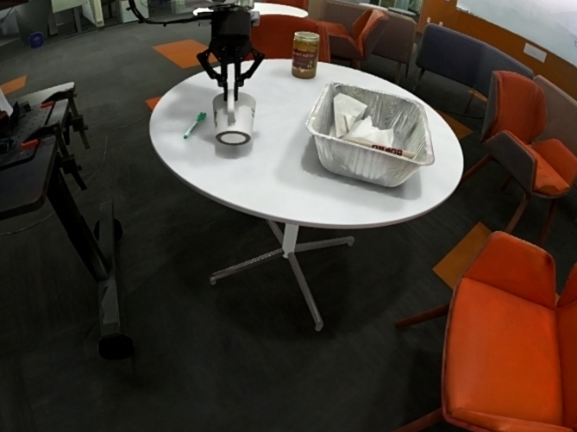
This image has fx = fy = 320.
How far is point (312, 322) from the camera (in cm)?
119.1
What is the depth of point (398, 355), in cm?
107.3
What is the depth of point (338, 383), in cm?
100.9
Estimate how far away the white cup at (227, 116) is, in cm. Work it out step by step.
Actual size ≈ 8.3 cm
Endpoints: (214, 114), (253, 120)
Apparent size = √((253 - 214)² + (120 - 114)²) = 39 px
Distance from the camera = focal length · actual size / apparent size = 320 · 8.3 / 39 = 68.1 cm
